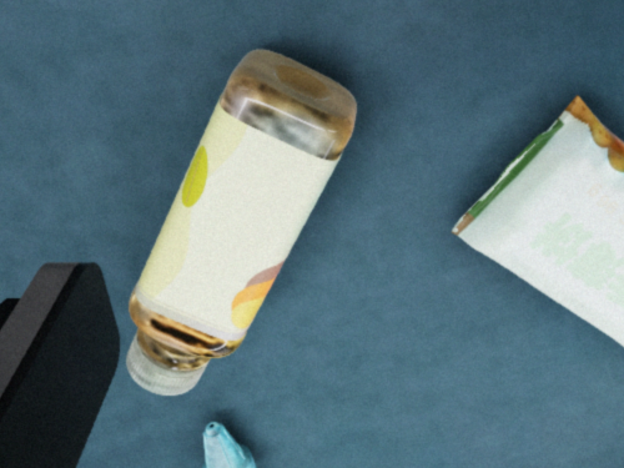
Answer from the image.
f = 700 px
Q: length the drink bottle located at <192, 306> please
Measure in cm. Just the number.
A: 16.9
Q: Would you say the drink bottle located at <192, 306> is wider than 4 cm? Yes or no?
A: yes
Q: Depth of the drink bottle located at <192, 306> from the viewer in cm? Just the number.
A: 33.0
